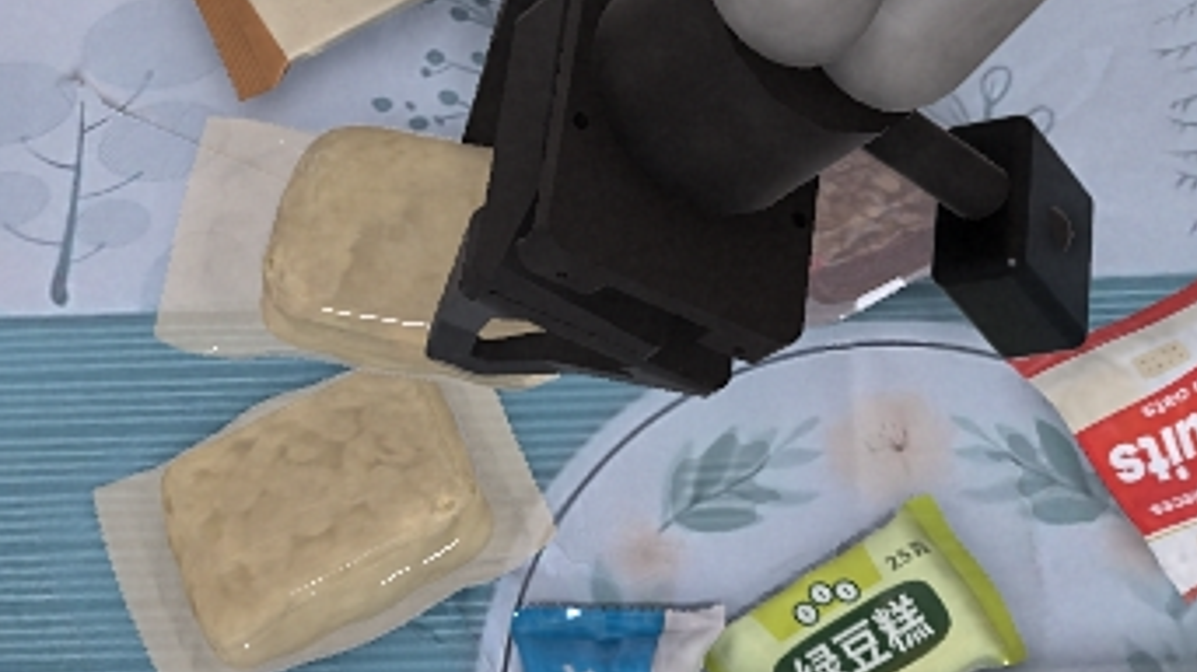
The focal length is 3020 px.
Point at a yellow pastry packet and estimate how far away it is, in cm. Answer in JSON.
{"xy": [278, 232], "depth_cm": 71.4}
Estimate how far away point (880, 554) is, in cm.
75.7
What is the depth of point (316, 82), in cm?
88.1
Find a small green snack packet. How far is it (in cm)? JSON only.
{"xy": [799, 666], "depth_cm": 74.2}
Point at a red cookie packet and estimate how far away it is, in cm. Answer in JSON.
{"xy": [1174, 456], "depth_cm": 78.1}
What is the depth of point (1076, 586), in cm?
76.9
